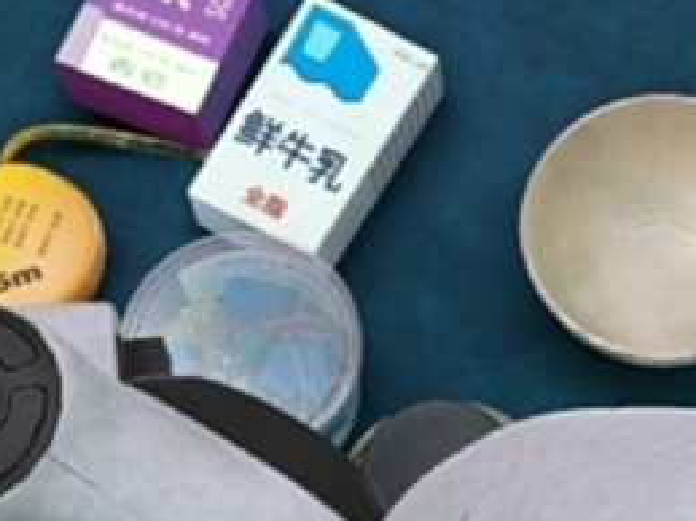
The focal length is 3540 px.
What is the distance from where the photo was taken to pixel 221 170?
150.7 cm

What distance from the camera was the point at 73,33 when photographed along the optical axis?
1.528 metres

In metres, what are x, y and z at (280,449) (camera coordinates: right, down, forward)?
(-0.020, 0.058, 1.080)

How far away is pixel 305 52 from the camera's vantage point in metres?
1.523

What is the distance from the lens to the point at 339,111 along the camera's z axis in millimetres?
1512

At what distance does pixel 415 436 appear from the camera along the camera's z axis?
4.591 ft

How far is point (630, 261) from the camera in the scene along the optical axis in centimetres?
151.4

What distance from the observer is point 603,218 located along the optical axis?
151.6 cm

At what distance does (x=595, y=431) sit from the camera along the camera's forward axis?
0.840 metres

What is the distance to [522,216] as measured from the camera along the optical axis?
1471mm
